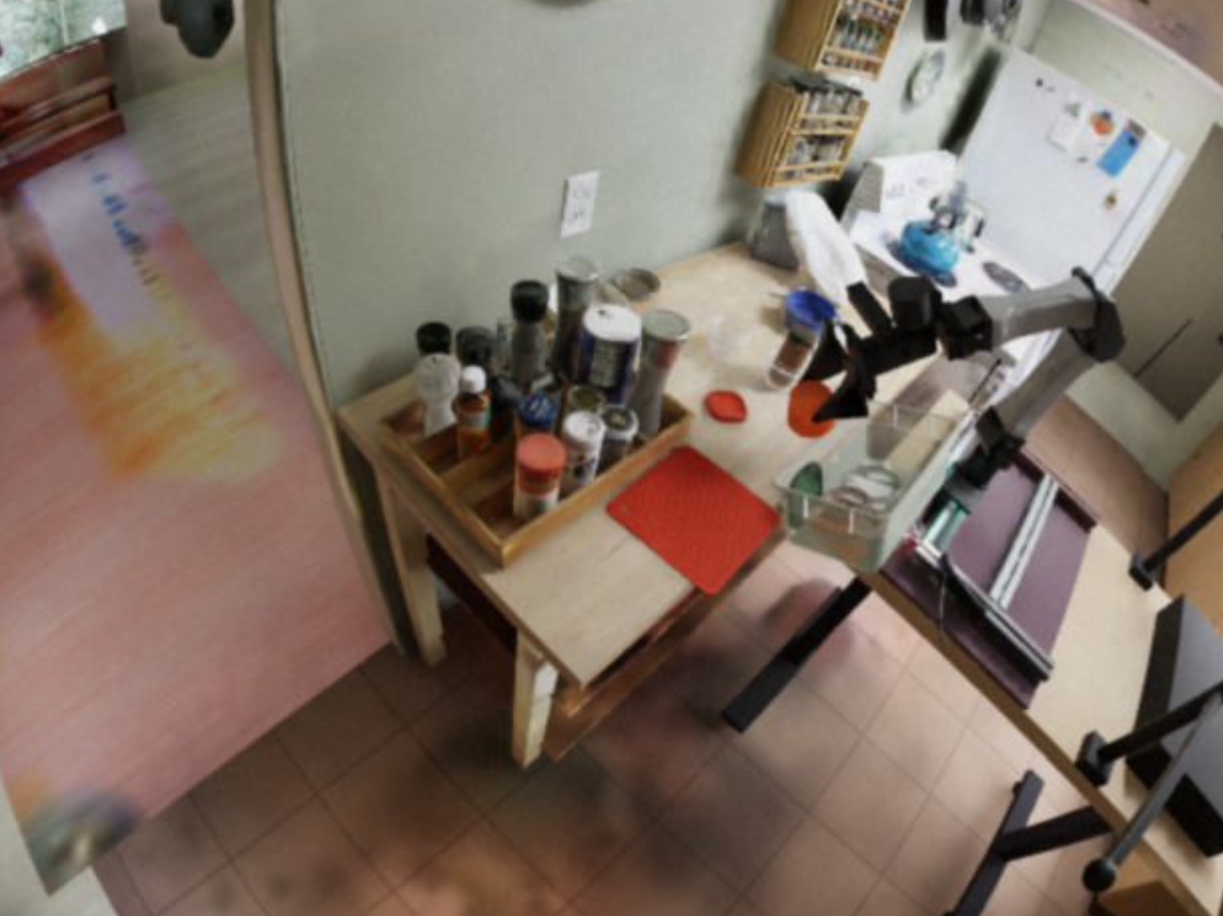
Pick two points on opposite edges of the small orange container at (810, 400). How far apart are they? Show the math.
Actual size ≈ 8.4 cm
Edge pixels: (810, 380), (810, 438)
Size in the image = 438 − 380 = 58 px
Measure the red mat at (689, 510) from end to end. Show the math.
Actual size ≈ 18.6 cm
Edge pixels: (643, 473), (747, 558)
Size in the image = √((747 − 643)² + (558 − 473)²) = 134 px
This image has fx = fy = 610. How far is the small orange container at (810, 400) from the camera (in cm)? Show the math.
Depth = focal length × actual size / size in the image = 610 × 8.4 / 58 = 88.3 cm
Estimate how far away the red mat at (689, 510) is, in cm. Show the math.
Depth = focal length × actual size / size in the image = 610 × 18.6 / 134 = 84.7 cm
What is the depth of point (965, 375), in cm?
148.1
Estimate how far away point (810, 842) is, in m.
1.411
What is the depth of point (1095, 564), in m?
1.018
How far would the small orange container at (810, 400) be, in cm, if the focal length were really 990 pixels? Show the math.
Depth = focal length × actual size / size in the image = 990 × 8.4 / 58 = 143.4 cm
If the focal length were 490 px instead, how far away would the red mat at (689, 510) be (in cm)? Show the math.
Depth = focal length × actual size / size in the image = 490 × 18.6 / 134 = 68.0 cm
